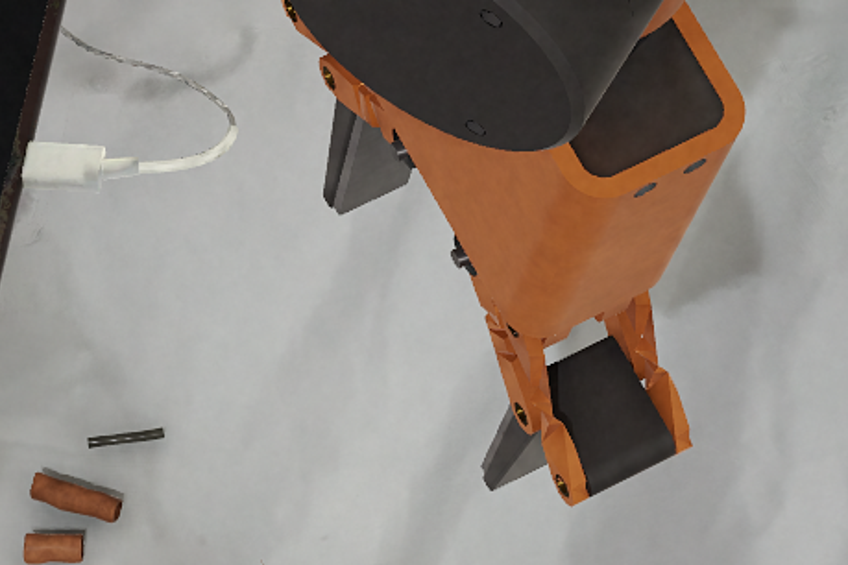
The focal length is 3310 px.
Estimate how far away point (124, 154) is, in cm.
106.0
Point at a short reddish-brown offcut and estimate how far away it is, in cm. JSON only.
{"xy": [45, 552], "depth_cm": 97.7}
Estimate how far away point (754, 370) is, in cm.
100.1
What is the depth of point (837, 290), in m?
1.01
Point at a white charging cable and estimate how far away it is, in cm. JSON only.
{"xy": [148, 167], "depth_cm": 94.7}
